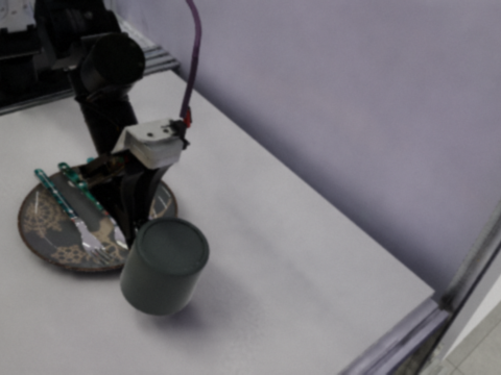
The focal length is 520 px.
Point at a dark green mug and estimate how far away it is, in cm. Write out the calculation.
Pixel: (176, 267)
Edge pixels: (159, 315), (170, 216)
Apparent span = sqrt((170 - 159)**2 + (315 - 216)**2) = 100 px
True span ~ 11.9 cm
Depth = focal length * true span / apparent span = 520 * 11.9 / 100 = 61.9 cm
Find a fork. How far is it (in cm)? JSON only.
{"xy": [39, 173], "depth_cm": 78.1}
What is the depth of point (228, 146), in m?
0.950
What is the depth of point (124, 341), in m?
0.637
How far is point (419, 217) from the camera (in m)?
0.801
